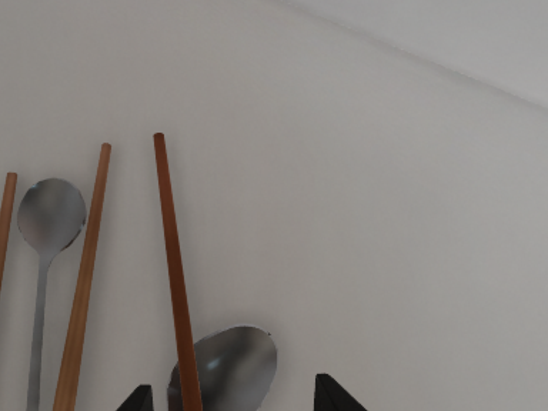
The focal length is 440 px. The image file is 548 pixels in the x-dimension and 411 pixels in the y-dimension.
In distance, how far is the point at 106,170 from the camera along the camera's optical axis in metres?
0.19

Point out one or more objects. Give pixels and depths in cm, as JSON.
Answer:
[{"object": "brown chopstick", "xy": [69, 380], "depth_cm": 17.7}, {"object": "small silver spoon", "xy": [49, 199], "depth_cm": 19.2}]

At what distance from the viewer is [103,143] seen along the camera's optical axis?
196 mm

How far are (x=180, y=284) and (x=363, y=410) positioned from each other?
104 millimetres

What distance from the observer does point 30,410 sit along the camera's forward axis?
17.5 cm

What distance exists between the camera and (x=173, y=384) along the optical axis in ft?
0.61

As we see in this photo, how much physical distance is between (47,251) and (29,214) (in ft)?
0.07

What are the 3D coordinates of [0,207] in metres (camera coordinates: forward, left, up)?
(0.188, 0.125, -0.001)

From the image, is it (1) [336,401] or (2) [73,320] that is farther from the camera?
(2) [73,320]

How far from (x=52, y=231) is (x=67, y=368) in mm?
60

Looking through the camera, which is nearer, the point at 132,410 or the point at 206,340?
the point at 132,410

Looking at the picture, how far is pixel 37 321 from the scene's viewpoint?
0.18 m

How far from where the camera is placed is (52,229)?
19.2 cm

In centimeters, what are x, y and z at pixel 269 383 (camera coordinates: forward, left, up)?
(18.9, 0.3, -7.5)

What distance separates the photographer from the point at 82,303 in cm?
18.3

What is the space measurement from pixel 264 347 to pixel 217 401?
0.03 m

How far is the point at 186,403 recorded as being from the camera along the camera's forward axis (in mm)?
175
